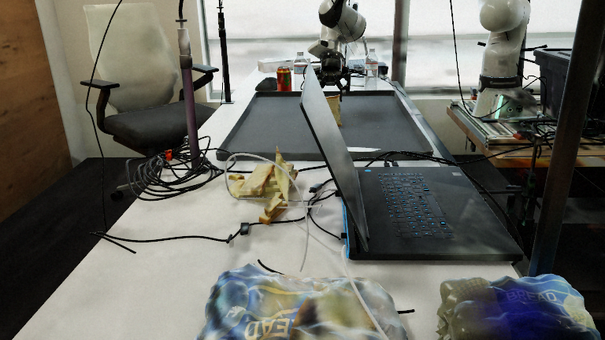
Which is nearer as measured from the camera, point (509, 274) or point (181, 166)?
point (509, 274)

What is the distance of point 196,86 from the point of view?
2722 mm

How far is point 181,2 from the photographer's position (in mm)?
1050

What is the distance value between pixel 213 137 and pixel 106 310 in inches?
34.71

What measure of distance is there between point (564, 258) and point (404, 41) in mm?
1963

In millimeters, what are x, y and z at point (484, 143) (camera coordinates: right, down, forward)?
(569, -83, 1413)

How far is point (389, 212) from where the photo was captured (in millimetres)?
901

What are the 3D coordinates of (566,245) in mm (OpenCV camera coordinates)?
(1040, 300, 1779)

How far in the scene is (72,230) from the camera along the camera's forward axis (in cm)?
245.0

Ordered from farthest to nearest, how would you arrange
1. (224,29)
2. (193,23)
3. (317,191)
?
(193,23)
(224,29)
(317,191)

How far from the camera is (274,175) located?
3.471 feet

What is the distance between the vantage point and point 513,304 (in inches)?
20.48

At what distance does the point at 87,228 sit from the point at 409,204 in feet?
6.84

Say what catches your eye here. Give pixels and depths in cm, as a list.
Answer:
- black laptop [380, 229]: 84.1 cm

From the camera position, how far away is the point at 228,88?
1.91m

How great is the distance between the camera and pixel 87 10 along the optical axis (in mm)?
2423

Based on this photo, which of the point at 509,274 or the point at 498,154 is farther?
the point at 498,154

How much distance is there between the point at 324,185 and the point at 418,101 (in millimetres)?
2381
